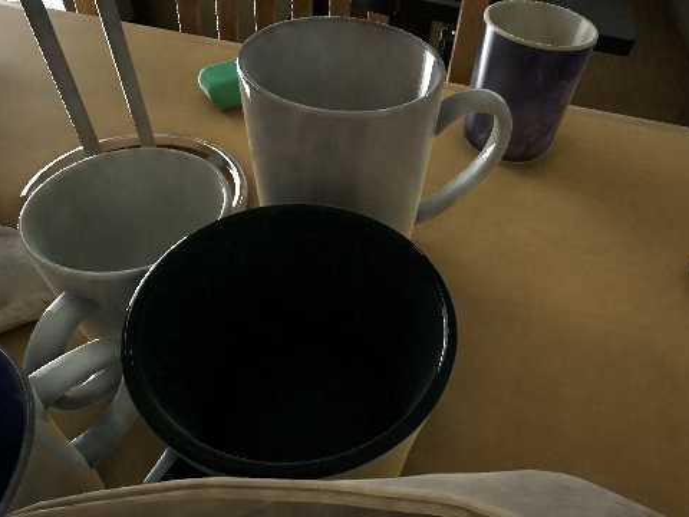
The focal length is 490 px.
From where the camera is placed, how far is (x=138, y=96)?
10.90 inches

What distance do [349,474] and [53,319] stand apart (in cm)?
11.8

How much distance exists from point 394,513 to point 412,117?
0.140 metres

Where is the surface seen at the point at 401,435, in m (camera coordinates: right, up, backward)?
(0.015, -0.048, -0.130)

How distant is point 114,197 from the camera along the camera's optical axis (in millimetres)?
235

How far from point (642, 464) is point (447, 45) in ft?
1.596

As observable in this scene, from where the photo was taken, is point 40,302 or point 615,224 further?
point 615,224

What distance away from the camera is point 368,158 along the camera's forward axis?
0.195 metres

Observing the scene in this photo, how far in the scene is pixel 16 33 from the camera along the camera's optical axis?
47.2cm

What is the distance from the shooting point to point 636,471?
21.2 centimetres

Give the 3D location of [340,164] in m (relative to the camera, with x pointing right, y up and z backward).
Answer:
(-0.001, 0.038, -0.196)

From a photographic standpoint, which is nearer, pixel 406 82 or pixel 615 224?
pixel 406 82

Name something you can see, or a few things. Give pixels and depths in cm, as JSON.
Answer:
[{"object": "dark mug", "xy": [343, 329], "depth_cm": 23.5}, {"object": "metal paper towel holder", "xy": [137, 105], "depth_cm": 27.9}, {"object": "tall white mug", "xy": [358, 96], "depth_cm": 26.5}]

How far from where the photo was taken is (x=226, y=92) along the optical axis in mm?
388

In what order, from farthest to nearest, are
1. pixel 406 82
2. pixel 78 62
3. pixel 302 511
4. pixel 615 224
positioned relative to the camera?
1. pixel 78 62
2. pixel 615 224
3. pixel 406 82
4. pixel 302 511

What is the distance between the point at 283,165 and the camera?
206 millimetres

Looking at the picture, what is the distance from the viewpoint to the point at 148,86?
0.420m

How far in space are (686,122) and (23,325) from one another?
198.4cm
